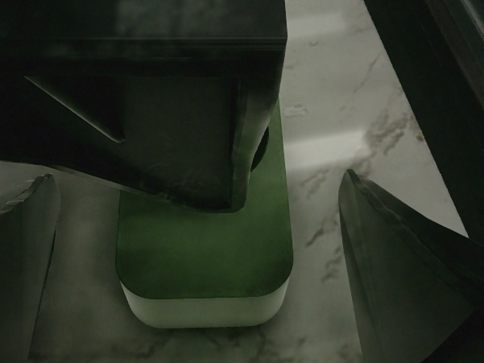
Q1. How far are the gripper fingertips from the point at (345, 4)?
A1. Approximately 11.7 centimeters.

Q2. In 3D, how far are the fingertips from the point at (454, 77)?
A2. Approximately 13.0 centimeters.

Q3. Is the point at (84, 184) to the gripper's left or to its right?
A3. Left.

